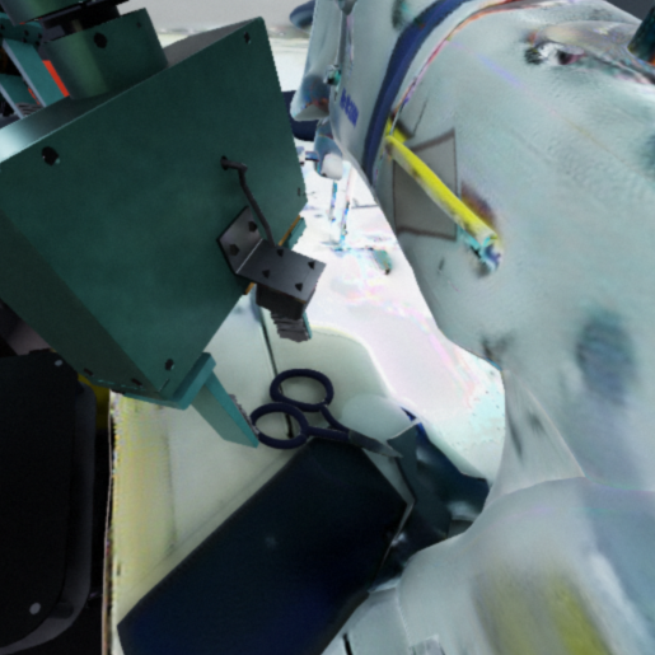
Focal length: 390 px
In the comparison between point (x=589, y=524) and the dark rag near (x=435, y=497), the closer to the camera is point (x=589, y=524).
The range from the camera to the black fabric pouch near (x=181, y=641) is 0.192 m.
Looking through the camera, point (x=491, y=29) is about 0.142 m away.
